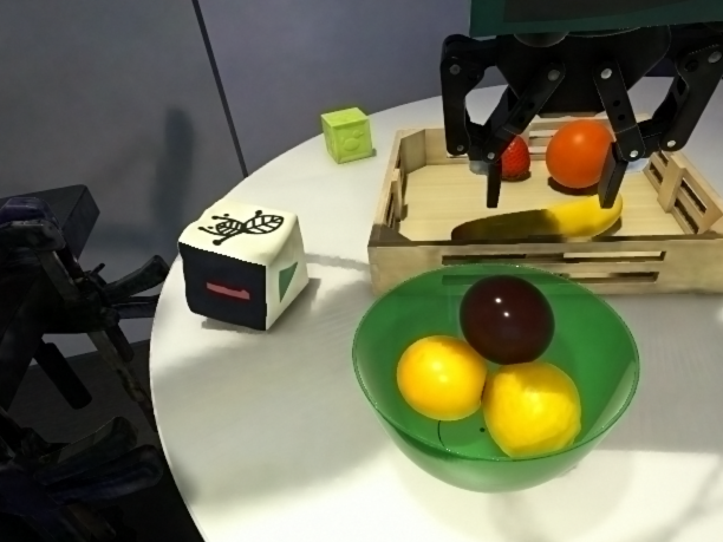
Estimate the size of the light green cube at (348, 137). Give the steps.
Real size: about 7.3 cm
Opposite edges: (343, 109), (353, 160)
Size in the image = sqrt((353 - 343)^2 + (160 - 109)^2) = 52 px
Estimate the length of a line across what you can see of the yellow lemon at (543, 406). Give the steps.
Real size: about 5.5 cm
Opposite edges: (484, 414), (579, 402)
Size in the image = sqrt((579 - 484)^2 + (414 - 402)^2) = 96 px
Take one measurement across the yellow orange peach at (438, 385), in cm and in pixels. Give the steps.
Real size: about 5.1 cm
Opposite edges: (430, 417), (452, 337)
Size in the image = sqrt((452 - 430)^2 + (417 - 337)^2) = 83 px
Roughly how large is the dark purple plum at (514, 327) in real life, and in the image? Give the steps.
Real size: about 6.0 cm
Opposite edges: (472, 285), (542, 355)
Size in the image = sqrt((542 - 472)^2 + (355 - 285)^2) = 99 px
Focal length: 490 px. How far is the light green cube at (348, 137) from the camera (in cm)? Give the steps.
Depth = focal length * real size / size in the image = 490 * 7.3 / 52 = 68.8 cm
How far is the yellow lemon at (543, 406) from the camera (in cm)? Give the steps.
Depth = focal length * real size / size in the image = 490 * 5.5 / 96 = 28.1 cm
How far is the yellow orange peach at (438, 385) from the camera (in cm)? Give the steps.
Depth = focal length * real size / size in the image = 490 * 5.1 / 83 = 30.1 cm
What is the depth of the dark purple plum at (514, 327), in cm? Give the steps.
Depth = focal length * real size / size in the image = 490 * 6.0 / 99 = 29.7 cm
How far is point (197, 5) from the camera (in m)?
1.09
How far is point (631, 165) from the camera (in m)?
0.30
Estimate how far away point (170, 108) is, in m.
1.20
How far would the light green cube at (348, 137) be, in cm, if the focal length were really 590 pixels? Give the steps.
Depth = focal length * real size / size in the image = 590 * 7.3 / 52 = 82.8 cm
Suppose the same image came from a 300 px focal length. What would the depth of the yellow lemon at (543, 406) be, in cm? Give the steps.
Depth = focal length * real size / size in the image = 300 * 5.5 / 96 = 17.2 cm
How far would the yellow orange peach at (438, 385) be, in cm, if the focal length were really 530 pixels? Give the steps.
Depth = focal length * real size / size in the image = 530 * 5.1 / 83 = 32.6 cm
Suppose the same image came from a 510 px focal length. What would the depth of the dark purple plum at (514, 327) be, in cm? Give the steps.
Depth = focal length * real size / size in the image = 510 * 6.0 / 99 = 30.9 cm
